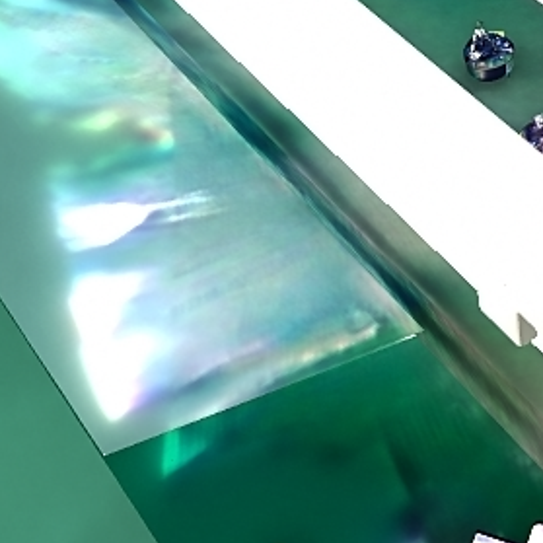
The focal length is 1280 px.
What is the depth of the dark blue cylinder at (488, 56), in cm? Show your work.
True size: about 7.2 cm
Opposite edges: (477, 79), (501, 31)
Apparent size = sqrt((501 - 477)^2 + (79 - 31)^2) = 54 px
Depth = focal length * true size / apparent size = 1280 * 7.2 / 54 = 170.7 cm
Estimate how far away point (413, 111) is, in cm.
58.8
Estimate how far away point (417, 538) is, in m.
1.335
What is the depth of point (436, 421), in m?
1.408
